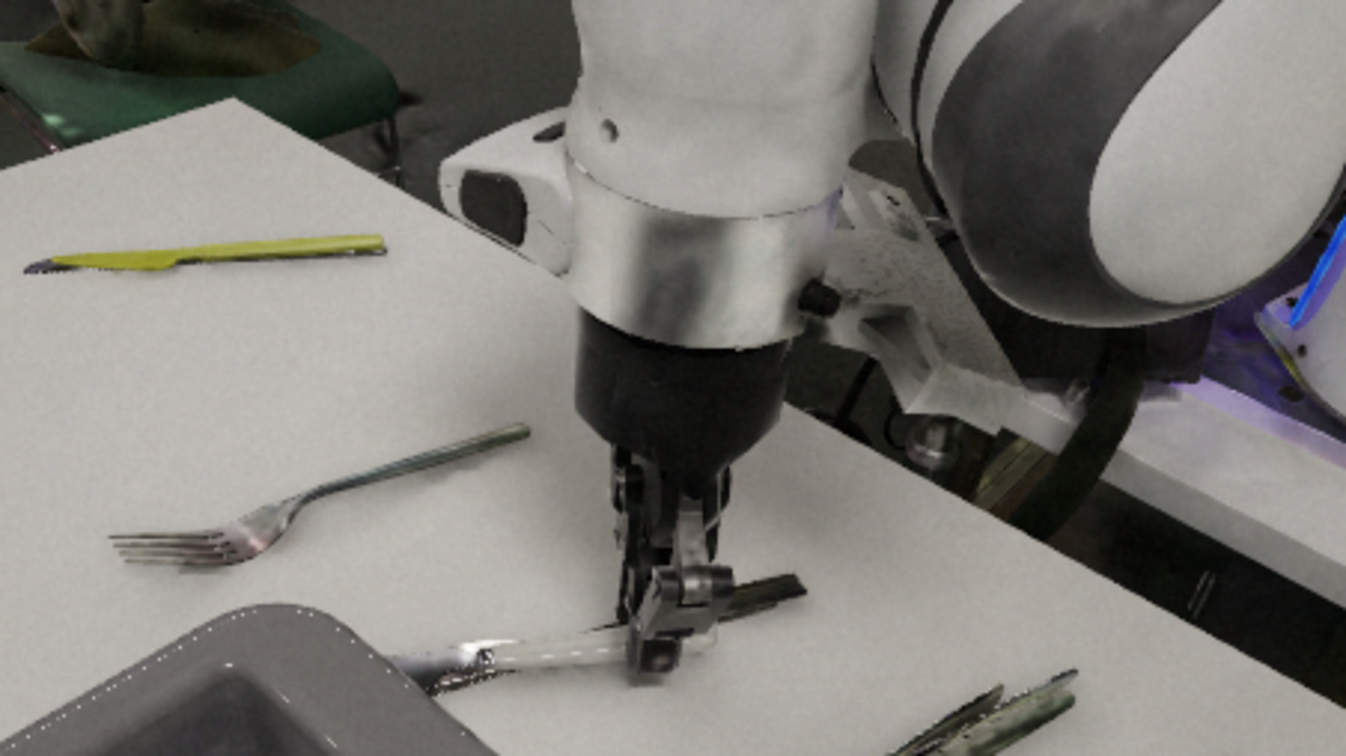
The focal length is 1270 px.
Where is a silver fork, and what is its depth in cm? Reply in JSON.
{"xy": [254, 537], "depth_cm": 57.1}
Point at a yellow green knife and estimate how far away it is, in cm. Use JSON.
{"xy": [314, 245], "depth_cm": 75.3}
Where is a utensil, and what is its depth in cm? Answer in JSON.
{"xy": [576, 647], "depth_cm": 52.7}
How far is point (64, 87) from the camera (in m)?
1.43
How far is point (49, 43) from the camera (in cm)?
151.0
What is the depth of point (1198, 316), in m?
0.66
